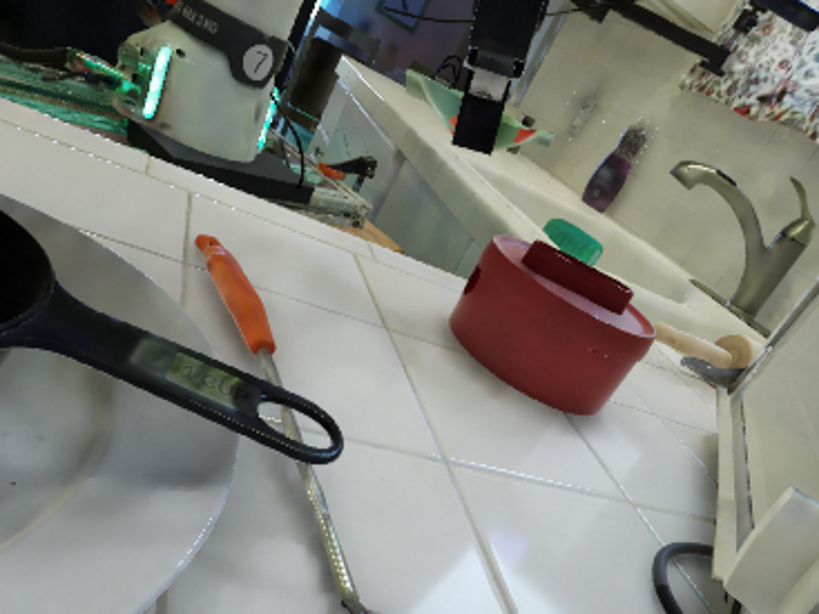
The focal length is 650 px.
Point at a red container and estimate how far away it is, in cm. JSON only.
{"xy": [507, 302], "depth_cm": 37.2}
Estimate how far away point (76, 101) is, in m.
0.775
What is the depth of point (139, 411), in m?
0.181
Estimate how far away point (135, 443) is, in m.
0.170
